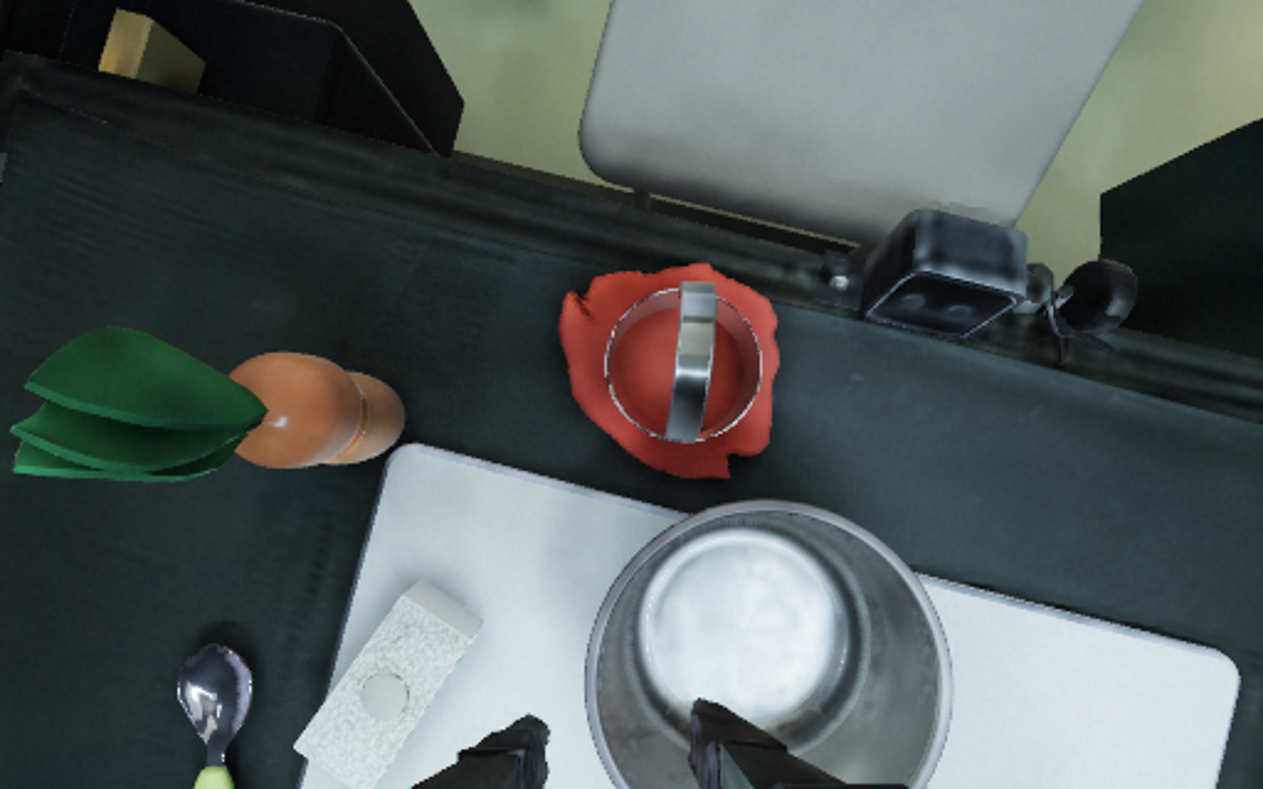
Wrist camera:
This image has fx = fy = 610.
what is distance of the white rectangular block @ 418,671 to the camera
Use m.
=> 0.232 meters.
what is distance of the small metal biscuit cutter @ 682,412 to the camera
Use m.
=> 0.186 meters.
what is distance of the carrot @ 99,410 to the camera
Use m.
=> 0.142 meters.
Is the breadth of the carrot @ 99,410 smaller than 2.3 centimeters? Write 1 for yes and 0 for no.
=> 0
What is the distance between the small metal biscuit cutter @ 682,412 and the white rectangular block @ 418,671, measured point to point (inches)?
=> Roughly 5.7 inches in a straight line.
